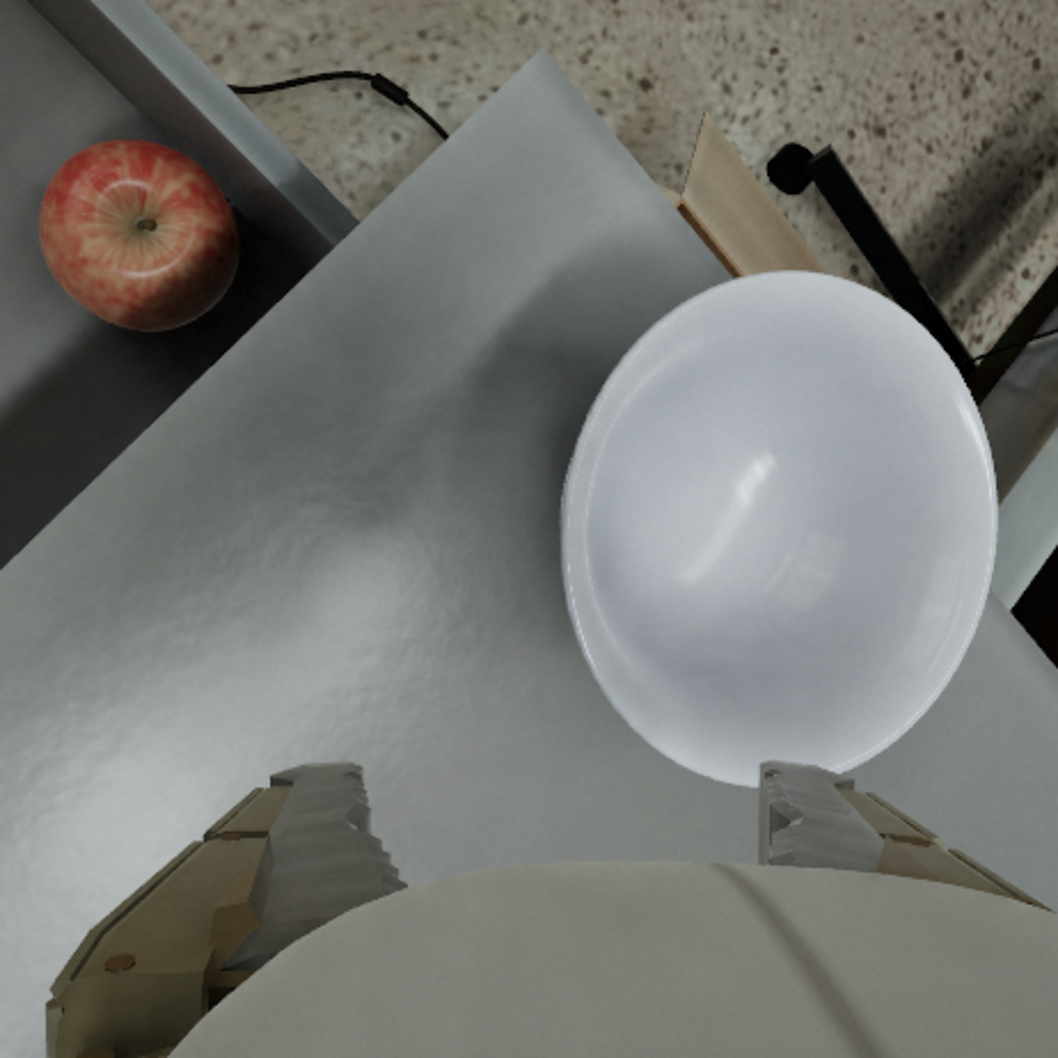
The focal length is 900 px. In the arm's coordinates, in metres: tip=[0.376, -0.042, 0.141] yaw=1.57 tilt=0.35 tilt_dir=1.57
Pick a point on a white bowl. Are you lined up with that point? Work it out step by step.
White bowl: at (749, 534)
Spot straight below the gripper: (436, 669)
Gap right in the picture ≈ 0.094 m
Gap up in the picture ≈ 0.035 m
Picture right, in the arm's axes = (cos(yaw), sin(yaw)) = (cos(1.57), sin(1.57)) = (0.001, 1.000)
Picture up, in the arm's axes = (-sin(yaw), cos(yaw)) = (-1.000, 0.001)
Move = gap right × picture right + gap up × picture up = 0.094 × (0.001, 1.000) + 0.035 × (-1.000, 0.001) = (-0.035, 0.094) m
New position = tip + move = (0.376, -0.042) + (-0.035, 0.094) = (0.341, 0.052) m
Distance to move = √((-0.035)² + 0.094²) = 0.100 m
Lined up (within 0.02 m)? 0.100 ≥ 0.02, so no
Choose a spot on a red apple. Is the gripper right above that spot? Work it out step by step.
Red apple: at (104, 234)
Spot straight below the gripper: (436, 669)
Gap right in the picture ≈ -0.095 m
Gap up in the picture ≈ 0.145 m
Picture right, in the arm's axes = (cos(yaw), sin(yaw)) = (cos(1.57), sin(1.57)) = (0.001, 1.000)
Picture up, in the arm's axes = (-sin(yaw), cos(yaw)) = (-1.000, 0.001)
Move = gap right × picture right + gap up × picture up = -0.095 × (0.001, 1.000) + 0.145 × (-1.000, 0.001) = (-0.145, -0.095) m
New position = tip + move = (0.376, -0.042) + (-0.145, -0.095) = (0.231, -0.137) m
Distance to move = √((-0.145)² + (-0.095)²) = 0.173 m
Lined up (within 0.02 m)? 0.173 ≥ 0.02, so no
